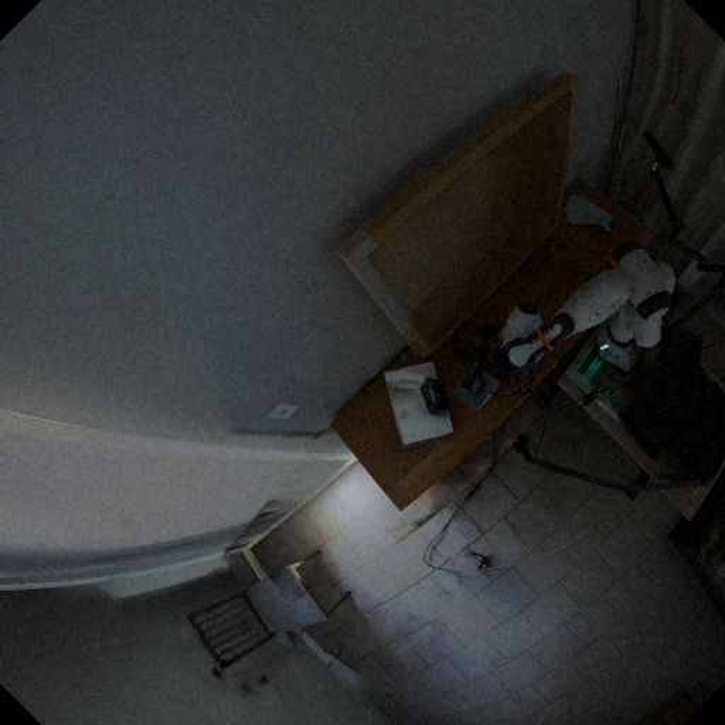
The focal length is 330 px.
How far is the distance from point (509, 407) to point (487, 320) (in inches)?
14.48

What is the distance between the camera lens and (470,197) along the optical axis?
740 mm

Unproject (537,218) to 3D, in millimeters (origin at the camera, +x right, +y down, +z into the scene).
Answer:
(671, -552, 1078)

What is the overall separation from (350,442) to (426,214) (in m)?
0.99

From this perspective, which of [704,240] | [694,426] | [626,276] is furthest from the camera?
[704,240]

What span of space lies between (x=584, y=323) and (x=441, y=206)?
1.543 feet

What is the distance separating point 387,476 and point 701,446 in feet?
4.39

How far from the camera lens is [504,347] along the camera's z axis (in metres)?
1.04

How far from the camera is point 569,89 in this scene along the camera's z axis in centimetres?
60.7

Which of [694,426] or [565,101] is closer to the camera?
[565,101]

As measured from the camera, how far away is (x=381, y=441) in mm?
1348

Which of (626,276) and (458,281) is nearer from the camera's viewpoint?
(626,276)

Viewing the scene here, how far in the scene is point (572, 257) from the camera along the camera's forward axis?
1.23 metres

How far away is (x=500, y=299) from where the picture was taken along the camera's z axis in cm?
131.4

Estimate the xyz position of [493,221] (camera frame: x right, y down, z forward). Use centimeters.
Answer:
(39.7, -42.7, 89.5)

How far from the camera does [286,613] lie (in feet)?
5.41

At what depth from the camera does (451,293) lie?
106.9cm
